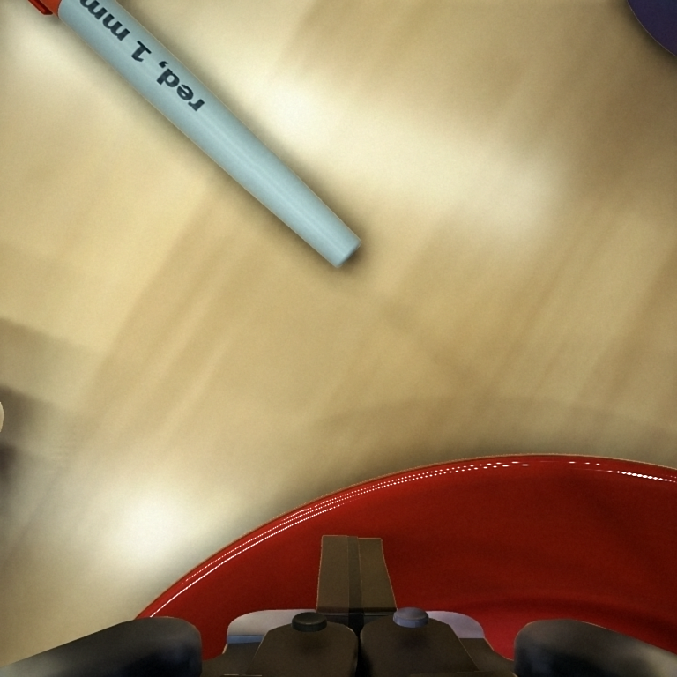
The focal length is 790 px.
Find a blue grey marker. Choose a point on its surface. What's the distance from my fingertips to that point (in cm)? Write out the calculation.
Where the fingertips would meet: at (352, 591), depth ≈ 14.5 cm
Blue grey marker: at (180, 95), depth ≈ 18.0 cm
Forward = object depth - fingertip depth = 18.0 - 14.5 = 3.5 cm
Right of the fingertips ≈ -3.9 cm
Down from the fingertips ≈ -10.2 cm
Straight-line distance = sqrt(forward^2 + right^2 + down^2) = sqrt(3.5^2 + (-3.9)^2 + (-10.2)^2) = 11.5 cm
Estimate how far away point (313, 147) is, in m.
0.19
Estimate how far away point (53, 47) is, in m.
0.19
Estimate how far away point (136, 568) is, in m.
0.20
